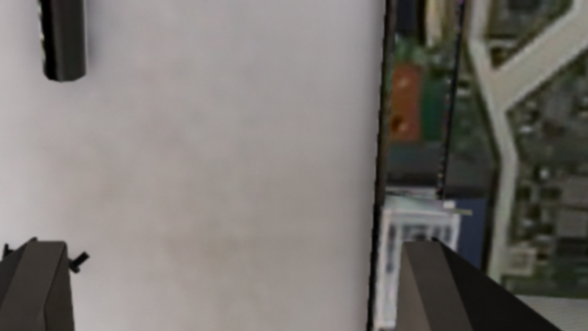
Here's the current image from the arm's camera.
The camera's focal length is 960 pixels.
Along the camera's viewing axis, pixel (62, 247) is 155mm out.
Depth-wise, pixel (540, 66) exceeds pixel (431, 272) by 34mm.
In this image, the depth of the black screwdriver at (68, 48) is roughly 195mm.
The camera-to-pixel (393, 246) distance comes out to 203mm.
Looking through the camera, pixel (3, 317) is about 136mm away.
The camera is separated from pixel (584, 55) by 183mm.
